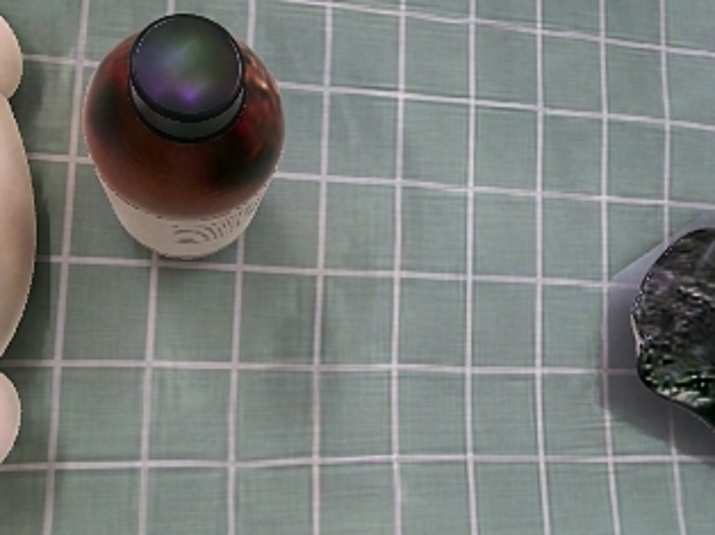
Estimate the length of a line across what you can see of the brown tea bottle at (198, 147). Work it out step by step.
Actual span ≈ 6.0 cm
Endpoints: (84, 139), (281, 153)
Span in the image = √((281 - 84)² + (153 - 139)²) = 197 px
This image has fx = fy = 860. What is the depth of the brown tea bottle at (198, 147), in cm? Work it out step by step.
Distance = focal length · actual span / span in the image = 860 · 6.0 / 197 = 26.2 cm
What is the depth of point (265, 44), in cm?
43.0
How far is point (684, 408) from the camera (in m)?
0.447
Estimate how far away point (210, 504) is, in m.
0.387
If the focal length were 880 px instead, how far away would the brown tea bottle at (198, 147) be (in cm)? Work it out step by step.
Distance = focal length · actual span / span in the image = 880 · 6.0 / 197 = 26.8 cm
